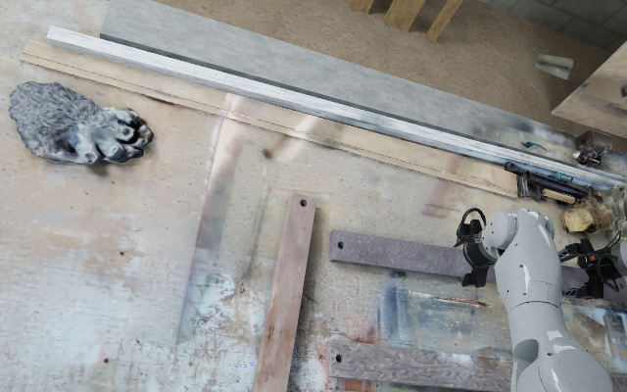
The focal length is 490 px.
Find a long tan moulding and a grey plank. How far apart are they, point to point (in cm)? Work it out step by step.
Long tan moulding: pixel (290, 118), depth: about 117.1 cm
Grey plank: pixel (370, 249), depth: about 109.3 cm
Difference in the image plane: about 35.6 cm
Depth difference = 117.1 - 109.3 = 7.8 cm
Total distance = sqrt(difference in the image plane^2 + depth difference^2) = sqrt(35.6^2 + 7.8^2) = 36.4 cm
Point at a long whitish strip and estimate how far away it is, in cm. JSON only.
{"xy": [294, 100], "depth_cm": 117.2}
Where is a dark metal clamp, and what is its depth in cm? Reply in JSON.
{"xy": [533, 190], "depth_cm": 138.3}
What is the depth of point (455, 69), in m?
2.64
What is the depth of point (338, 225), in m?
1.11
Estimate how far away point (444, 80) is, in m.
2.57
